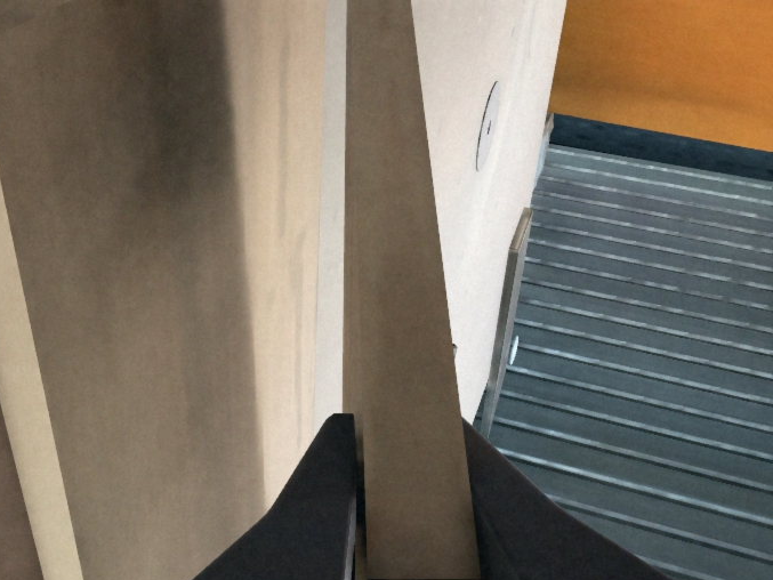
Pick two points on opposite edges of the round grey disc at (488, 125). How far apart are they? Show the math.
Actual size: about 9.5 cm
Edges: (479, 172), (497, 81)
Size in pixels = sqrt((497 - 479)^2 + (172 - 81)^2) = 93 px
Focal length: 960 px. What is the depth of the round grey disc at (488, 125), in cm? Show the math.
Depth = focal length * actual size / size in pixels = 960 * 9.5 / 93 = 98.1 cm
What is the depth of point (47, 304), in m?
0.16
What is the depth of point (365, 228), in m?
0.12
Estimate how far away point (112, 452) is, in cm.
19.8
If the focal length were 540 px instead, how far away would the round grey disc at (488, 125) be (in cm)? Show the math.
Depth = focal length * actual size / size in pixels = 540 * 9.5 / 93 = 55.2 cm
